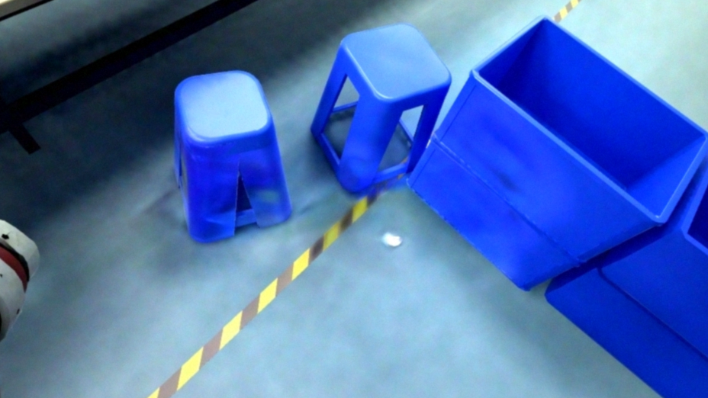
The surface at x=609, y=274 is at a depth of 1.24 meters.
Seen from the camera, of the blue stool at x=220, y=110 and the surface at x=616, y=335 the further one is the surface at x=616, y=335.
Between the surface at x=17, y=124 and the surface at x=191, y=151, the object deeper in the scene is the surface at x=17, y=124.
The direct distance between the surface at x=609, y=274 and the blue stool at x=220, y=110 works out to 1.19 meters.
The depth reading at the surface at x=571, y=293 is 1.39 meters.
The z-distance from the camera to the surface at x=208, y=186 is 1.17 meters.
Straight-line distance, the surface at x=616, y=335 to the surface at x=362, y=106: 1.11 meters.
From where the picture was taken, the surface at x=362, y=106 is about 1.29 meters away.
